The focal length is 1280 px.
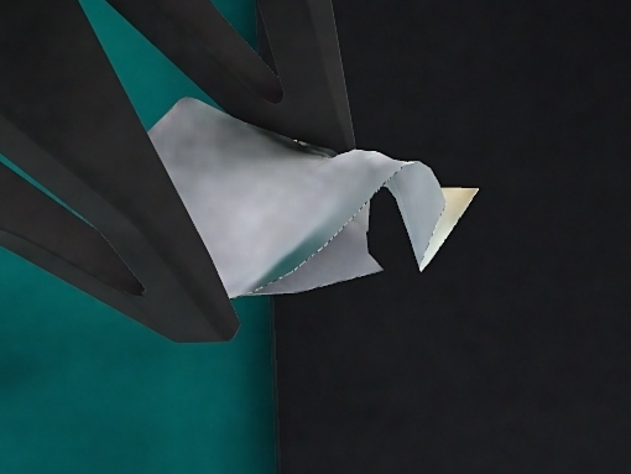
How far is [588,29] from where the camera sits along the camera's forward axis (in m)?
0.299

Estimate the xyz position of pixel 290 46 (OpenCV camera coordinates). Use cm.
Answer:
(-0.4, -3.1, 20.8)

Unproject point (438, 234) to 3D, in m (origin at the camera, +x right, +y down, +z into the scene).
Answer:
(0.020, 0.000, 0.205)

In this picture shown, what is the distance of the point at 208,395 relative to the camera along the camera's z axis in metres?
0.254

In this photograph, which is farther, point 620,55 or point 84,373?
point 620,55

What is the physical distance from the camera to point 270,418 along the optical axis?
25.0 centimetres

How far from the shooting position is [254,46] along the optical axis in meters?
0.315

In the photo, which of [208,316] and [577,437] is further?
[577,437]

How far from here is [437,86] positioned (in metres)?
0.288

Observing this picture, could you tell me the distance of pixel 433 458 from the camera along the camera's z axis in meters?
0.230

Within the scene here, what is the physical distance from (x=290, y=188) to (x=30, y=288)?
0.277 ft

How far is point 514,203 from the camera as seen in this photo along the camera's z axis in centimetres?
26.7

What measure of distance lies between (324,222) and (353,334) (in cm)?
5.4

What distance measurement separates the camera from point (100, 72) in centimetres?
16.0

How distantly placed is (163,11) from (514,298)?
0.289ft

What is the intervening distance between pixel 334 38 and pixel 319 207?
0.029 m

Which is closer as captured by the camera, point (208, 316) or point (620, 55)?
point (208, 316)
